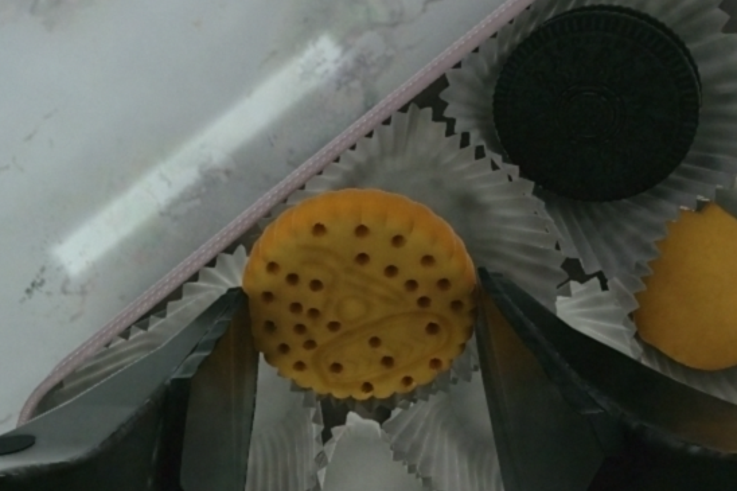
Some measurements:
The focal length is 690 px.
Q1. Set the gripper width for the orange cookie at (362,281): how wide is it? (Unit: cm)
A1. 4.5 cm.

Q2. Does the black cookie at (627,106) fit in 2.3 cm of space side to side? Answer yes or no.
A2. No.

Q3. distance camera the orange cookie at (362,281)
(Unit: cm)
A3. 13.3 cm.

